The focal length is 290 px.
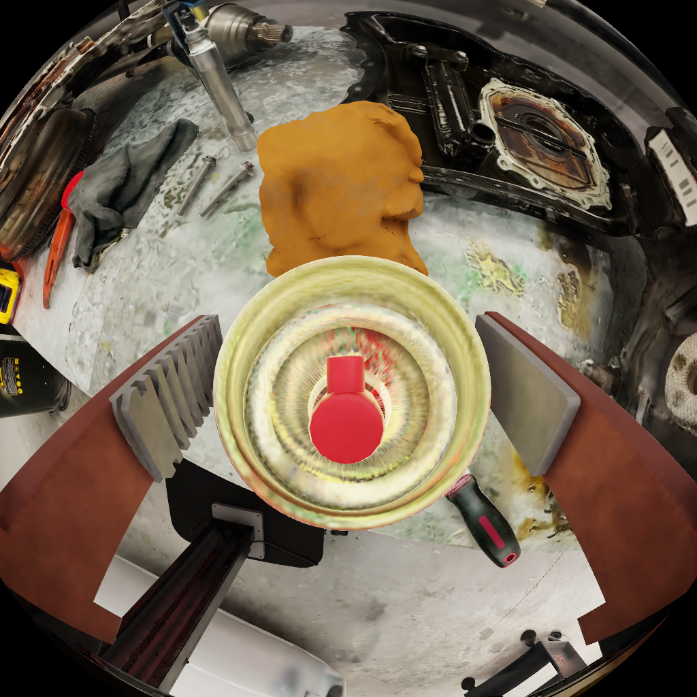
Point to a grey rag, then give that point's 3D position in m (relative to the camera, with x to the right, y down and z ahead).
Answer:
(133, 167), at (-0.234, -0.196, 0.205)

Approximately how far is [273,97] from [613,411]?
0.37 meters

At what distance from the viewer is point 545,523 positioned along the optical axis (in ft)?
0.66

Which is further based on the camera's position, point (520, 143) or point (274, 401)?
point (520, 143)

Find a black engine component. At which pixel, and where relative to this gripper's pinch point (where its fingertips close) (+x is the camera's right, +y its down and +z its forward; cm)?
(439, 65), offset (9.2, -28.3, 10.2)

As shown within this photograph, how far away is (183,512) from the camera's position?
75.9cm

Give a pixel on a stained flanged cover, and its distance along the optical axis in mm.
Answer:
(551, 170), 201 mm

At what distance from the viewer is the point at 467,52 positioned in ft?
0.66

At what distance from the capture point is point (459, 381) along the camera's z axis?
48 mm

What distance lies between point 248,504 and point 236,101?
0.93 metres

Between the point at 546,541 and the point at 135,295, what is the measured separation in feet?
1.56

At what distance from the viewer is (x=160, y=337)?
0.705 feet

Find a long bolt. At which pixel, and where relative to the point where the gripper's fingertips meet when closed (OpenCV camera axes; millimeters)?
[248, 167], offset (-87, -159, 132)

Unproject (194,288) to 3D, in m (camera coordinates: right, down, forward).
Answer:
(-0.131, -0.050, 0.216)

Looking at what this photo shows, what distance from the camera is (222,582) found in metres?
0.46

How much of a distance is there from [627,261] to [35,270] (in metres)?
0.78

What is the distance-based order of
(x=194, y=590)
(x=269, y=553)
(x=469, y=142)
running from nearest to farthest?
(x=469, y=142) → (x=194, y=590) → (x=269, y=553)

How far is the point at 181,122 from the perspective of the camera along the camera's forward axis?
20.3 cm

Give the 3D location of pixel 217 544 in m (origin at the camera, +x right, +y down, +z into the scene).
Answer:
(-0.355, 0.530, 0.596)

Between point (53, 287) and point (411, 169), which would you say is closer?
point (411, 169)

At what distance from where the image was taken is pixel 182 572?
467 millimetres
